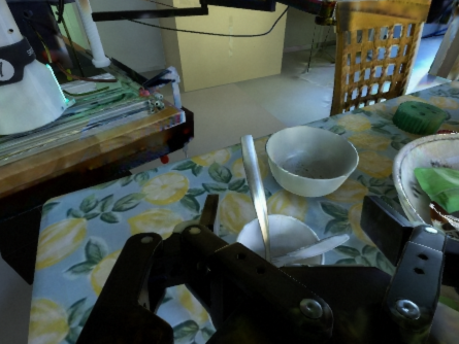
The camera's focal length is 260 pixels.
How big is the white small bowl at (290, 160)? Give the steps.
Actual span ≈ 14.0 cm
Edge pixels: (268, 161), (357, 161)
Span in pixels = 357 - 268 = 89 px
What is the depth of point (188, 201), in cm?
42.4
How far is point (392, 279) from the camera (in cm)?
7.9
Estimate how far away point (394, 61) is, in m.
0.970
